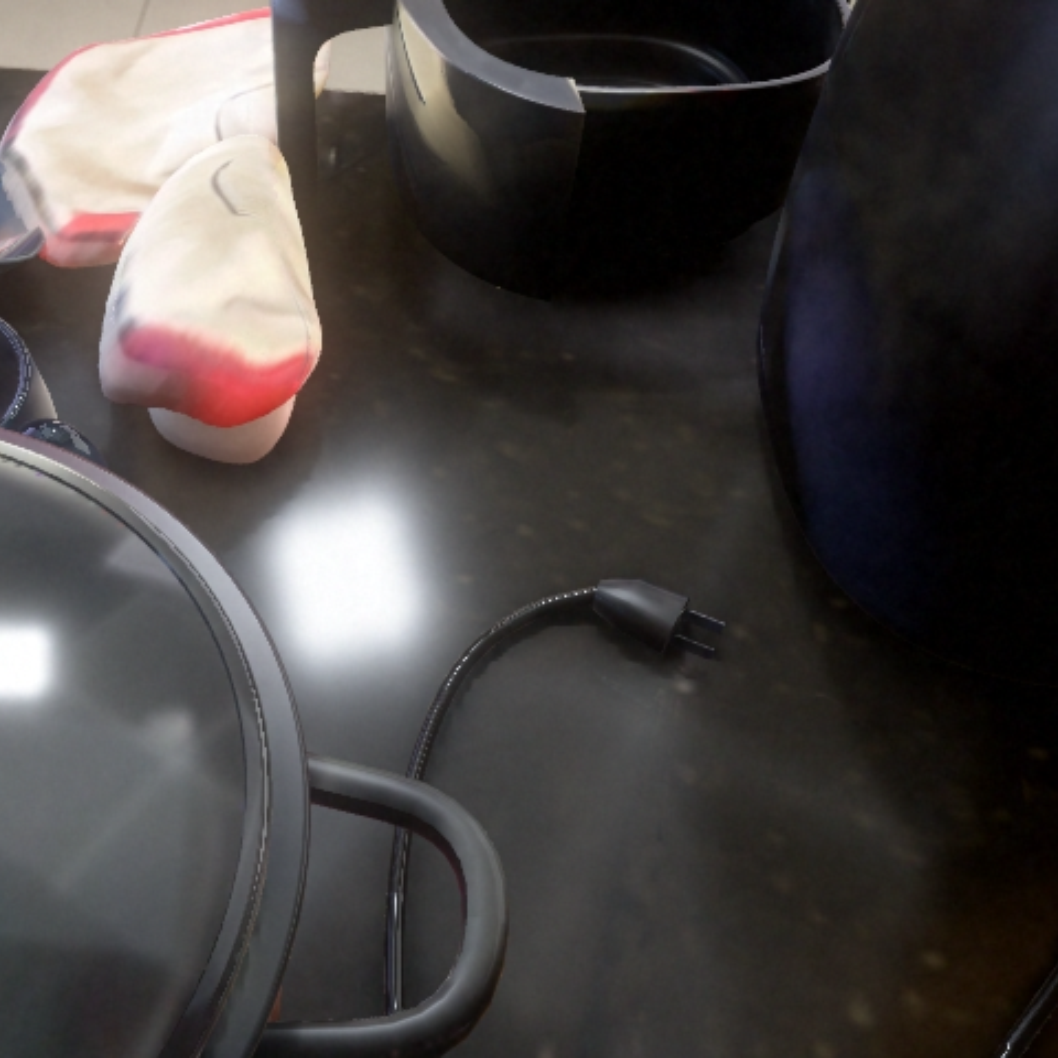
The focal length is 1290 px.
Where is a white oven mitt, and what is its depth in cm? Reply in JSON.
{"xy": [168, 184], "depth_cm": 52.9}
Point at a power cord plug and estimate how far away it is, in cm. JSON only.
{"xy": [642, 622], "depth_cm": 43.5}
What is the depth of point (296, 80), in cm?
55.3
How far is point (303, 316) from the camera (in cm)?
48.0
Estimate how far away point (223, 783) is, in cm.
23.5
